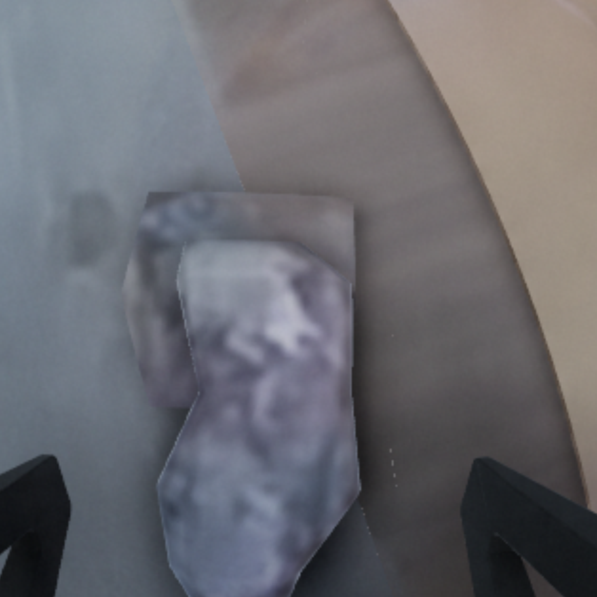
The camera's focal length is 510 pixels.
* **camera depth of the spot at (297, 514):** 5 in
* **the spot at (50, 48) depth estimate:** 6 in
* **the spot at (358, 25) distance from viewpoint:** 6 in
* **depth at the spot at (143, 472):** 5 in
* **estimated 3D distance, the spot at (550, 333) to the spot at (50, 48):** 7 in
